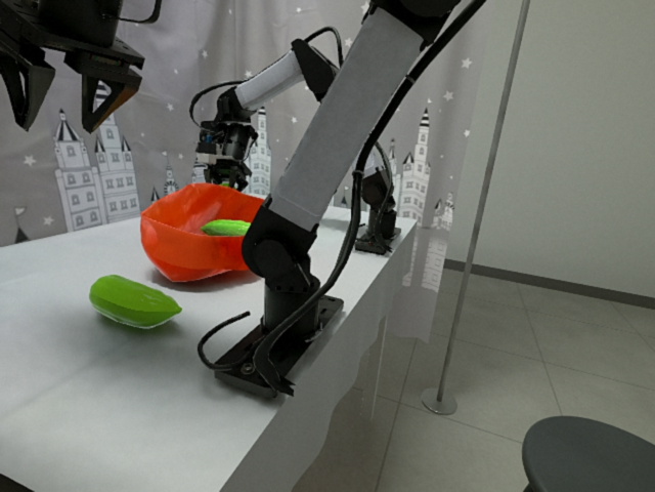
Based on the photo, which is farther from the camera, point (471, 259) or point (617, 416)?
point (617, 416)

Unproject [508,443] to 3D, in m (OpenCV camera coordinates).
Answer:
(0.629, 0.687, 1.221)

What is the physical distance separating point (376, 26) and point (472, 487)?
1249mm

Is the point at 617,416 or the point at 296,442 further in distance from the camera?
the point at 617,416

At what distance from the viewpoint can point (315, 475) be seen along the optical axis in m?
1.05

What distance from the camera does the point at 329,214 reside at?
1.06 meters

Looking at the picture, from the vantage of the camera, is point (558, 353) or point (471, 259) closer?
point (471, 259)

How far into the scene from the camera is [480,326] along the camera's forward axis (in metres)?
1.99

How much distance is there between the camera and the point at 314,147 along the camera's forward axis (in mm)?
325

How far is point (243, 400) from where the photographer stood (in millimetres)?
317

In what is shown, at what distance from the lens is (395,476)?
42.06 inches

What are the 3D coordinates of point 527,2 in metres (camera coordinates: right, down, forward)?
(0.547, -0.665, 0.958)

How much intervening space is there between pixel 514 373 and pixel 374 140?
1.64m

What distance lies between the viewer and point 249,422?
29.4 cm

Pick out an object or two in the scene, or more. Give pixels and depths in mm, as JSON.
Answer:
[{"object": "green vegetable", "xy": [104, 291], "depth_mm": 405}]

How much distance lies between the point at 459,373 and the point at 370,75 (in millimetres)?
1554

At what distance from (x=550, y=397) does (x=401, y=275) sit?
3.542 feet

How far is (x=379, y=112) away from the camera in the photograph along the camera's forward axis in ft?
1.05
